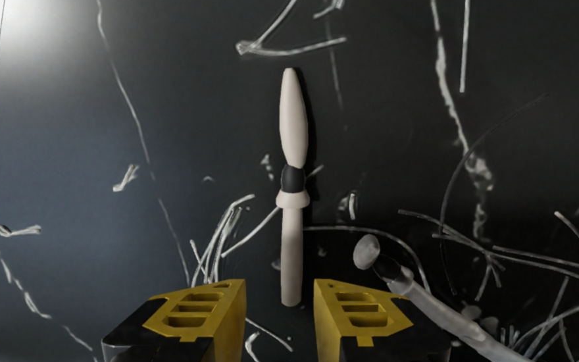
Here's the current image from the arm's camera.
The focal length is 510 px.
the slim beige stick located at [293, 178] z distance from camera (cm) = 19.1
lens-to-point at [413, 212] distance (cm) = 20.5
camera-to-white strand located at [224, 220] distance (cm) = 20.5
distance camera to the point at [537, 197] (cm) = 20.4
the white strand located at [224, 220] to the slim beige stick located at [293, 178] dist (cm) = 3.6
